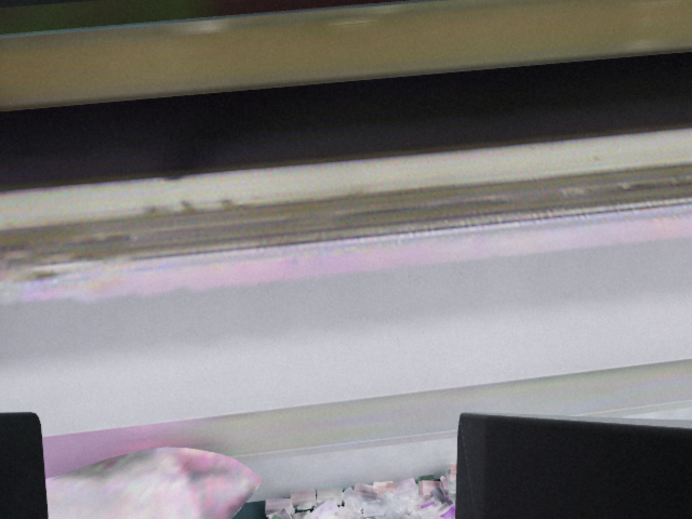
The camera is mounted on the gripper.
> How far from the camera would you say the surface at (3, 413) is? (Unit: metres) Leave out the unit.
0.076
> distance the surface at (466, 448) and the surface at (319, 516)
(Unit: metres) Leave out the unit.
0.222
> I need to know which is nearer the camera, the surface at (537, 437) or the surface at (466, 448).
surface at (537, 437)
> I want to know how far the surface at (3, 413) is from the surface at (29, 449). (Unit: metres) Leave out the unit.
0.008
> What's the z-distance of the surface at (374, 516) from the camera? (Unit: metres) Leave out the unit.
0.287
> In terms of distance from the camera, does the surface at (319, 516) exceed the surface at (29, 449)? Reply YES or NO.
YES
